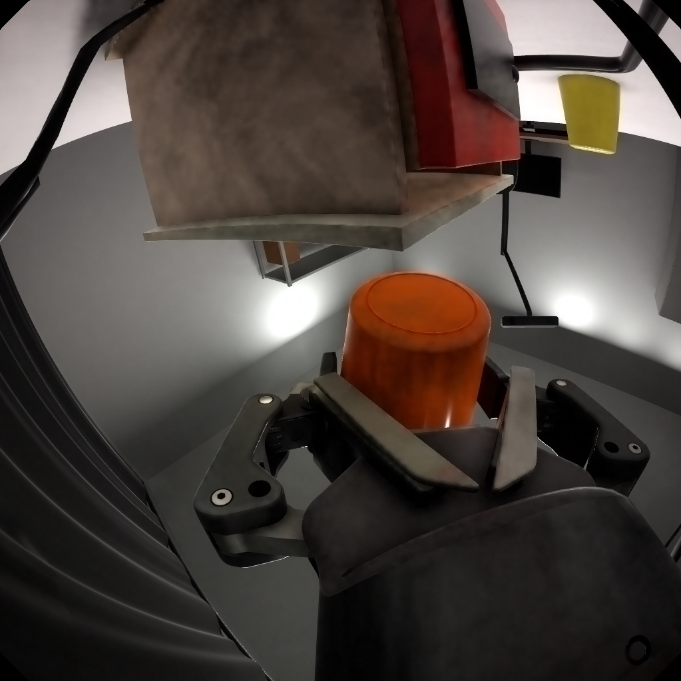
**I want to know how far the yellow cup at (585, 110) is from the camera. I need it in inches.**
7.7 in.

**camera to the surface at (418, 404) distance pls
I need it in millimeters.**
115 mm.

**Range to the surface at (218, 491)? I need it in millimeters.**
69 mm.

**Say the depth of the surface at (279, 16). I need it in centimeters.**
4.9 cm.

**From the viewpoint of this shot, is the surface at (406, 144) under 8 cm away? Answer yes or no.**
Yes.

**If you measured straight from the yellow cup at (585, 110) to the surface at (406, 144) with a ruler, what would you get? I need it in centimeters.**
33.3 cm.

